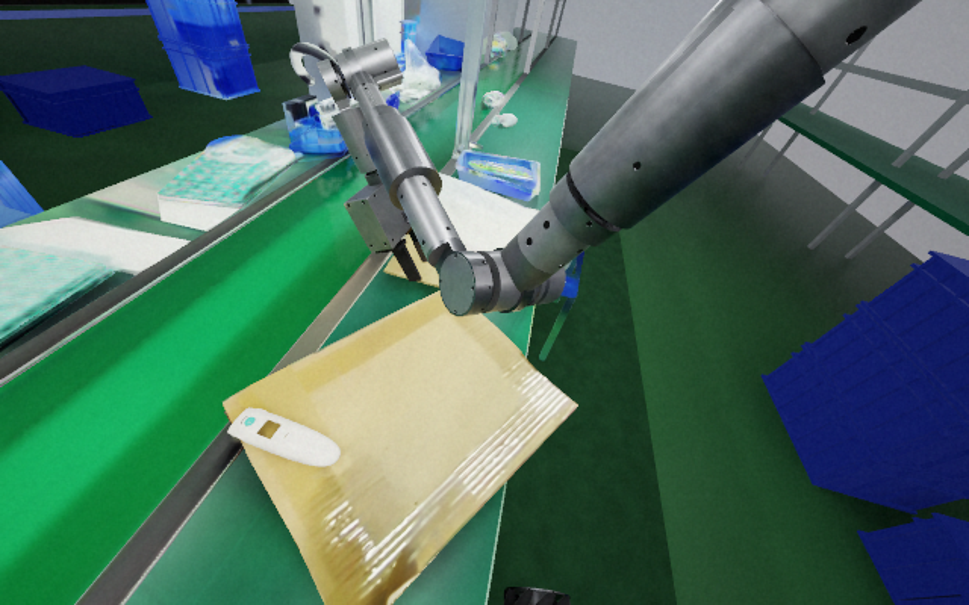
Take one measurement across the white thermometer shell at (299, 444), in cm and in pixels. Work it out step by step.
True span: about 13.6 cm
Edges: (236, 419), (337, 459)
Apparent span = sqrt((337 - 236)^2 + (459 - 419)^2) = 109 px
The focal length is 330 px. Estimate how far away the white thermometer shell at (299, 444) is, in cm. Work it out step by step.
Distance = focal length * true span / apparent span = 330 * 13.6 / 109 = 41.2 cm
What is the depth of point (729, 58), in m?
0.15
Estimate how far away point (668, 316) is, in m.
2.02
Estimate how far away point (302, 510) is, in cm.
35.9
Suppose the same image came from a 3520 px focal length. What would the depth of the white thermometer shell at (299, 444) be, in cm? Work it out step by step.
Distance = focal length * true span / apparent span = 3520 * 13.6 / 109 = 439.2 cm
